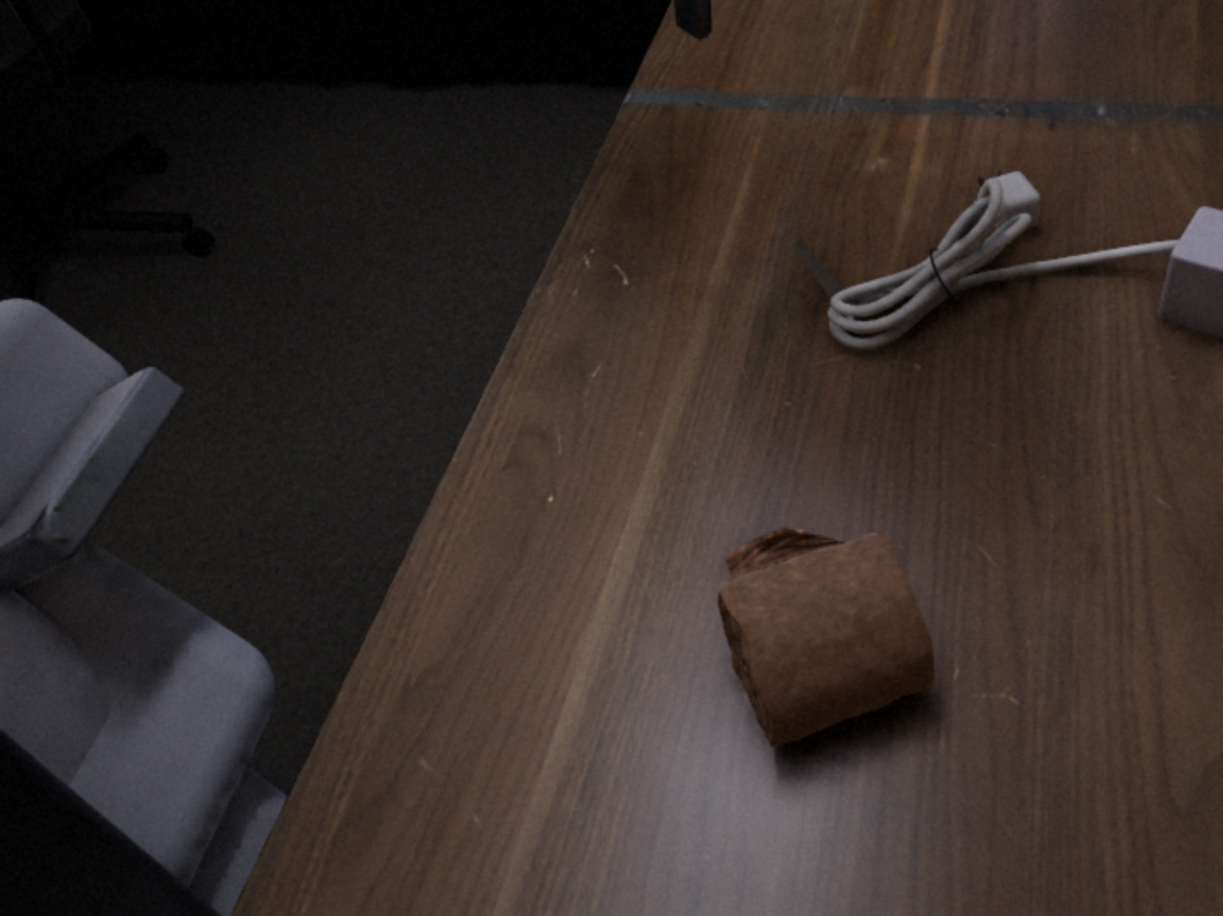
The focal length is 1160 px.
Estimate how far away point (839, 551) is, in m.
0.484
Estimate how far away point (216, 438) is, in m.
1.924
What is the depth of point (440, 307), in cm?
207.3
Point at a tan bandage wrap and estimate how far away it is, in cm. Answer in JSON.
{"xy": [844, 660], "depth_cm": 46.1}
